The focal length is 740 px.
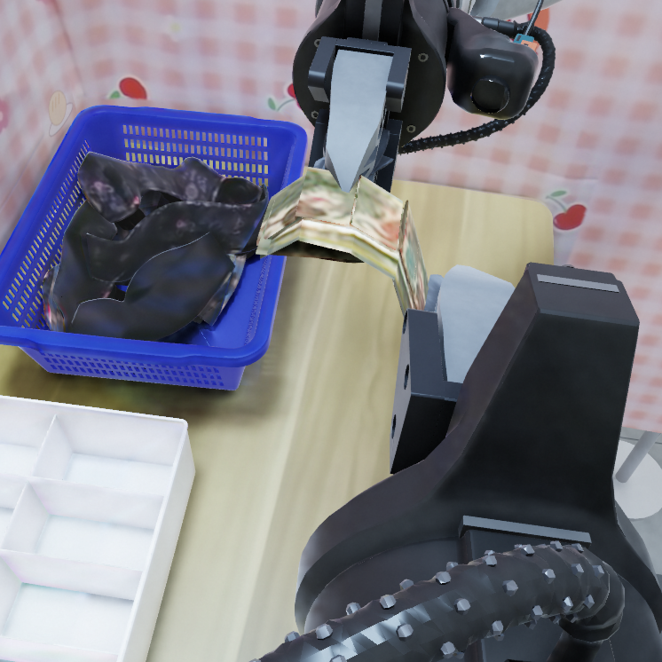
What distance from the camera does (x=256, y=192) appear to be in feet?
2.756

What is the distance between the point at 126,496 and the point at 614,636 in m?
0.529

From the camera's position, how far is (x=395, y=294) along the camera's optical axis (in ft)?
2.722

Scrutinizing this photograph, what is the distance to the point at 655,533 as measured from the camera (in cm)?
146.2

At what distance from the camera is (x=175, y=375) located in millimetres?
708

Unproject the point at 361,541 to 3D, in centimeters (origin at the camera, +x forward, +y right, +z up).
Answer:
(13.7, 0.6, -3.9)

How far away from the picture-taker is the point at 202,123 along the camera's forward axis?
0.847m

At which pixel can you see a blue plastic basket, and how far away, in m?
(99, 357), 0.635 m

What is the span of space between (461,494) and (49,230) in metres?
0.713

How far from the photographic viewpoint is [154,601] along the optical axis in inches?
22.75

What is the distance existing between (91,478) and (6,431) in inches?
3.56

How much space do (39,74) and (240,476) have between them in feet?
1.702

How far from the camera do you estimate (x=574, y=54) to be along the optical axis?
79.8 centimetres

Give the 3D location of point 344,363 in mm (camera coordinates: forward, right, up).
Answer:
(764, 14, -33)

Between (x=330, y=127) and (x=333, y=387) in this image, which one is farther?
(x=333, y=387)

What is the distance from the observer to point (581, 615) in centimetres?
7.8

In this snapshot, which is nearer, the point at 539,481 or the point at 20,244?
the point at 539,481

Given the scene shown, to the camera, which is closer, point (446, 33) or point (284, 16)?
point (446, 33)
